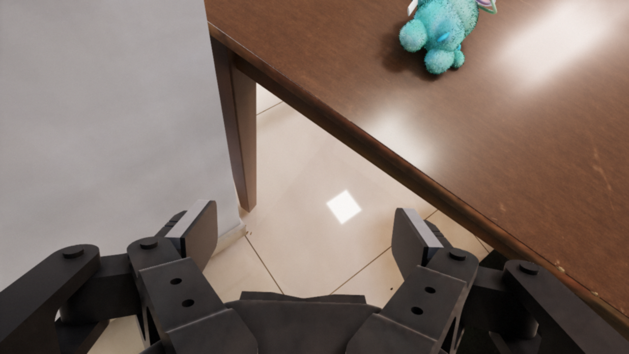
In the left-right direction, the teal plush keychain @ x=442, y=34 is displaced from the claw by 12.8 centimeters right.
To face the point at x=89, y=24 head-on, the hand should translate 14.1 centimeters left and 9.3 centimeters up.
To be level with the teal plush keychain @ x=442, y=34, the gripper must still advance 21.3 centimeters.
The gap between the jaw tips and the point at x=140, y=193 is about 36.9 centimeters.
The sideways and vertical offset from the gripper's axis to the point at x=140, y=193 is 22.0 centimeters left and 8.8 centimeters down.
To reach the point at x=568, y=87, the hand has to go right.
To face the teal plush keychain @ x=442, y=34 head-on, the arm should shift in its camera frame up.
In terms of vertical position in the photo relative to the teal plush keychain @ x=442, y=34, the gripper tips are further down.
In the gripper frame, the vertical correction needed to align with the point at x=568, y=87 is 4.7 centimeters up.
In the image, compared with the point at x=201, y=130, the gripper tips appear lower.
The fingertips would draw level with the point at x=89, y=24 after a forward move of 10.4 centimeters.
